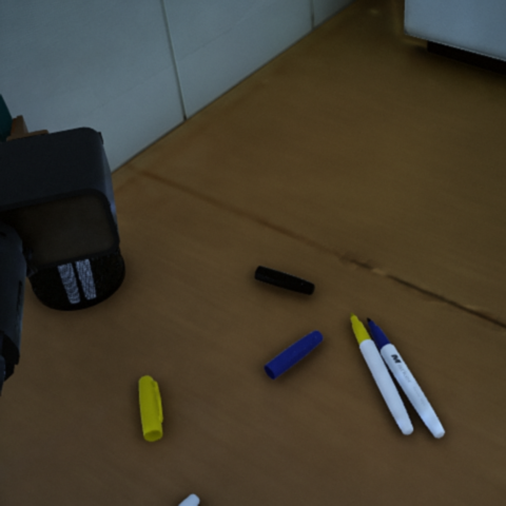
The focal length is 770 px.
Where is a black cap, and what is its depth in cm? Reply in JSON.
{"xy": [283, 280], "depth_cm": 65.3}
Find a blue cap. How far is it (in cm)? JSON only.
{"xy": [286, 363], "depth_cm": 59.1}
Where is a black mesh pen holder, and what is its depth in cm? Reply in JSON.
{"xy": [115, 267], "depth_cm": 68.8}
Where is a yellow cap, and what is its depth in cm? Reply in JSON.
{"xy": [147, 385], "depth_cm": 57.7}
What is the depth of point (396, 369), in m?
0.584
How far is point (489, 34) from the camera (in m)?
0.869
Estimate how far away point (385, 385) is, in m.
0.573
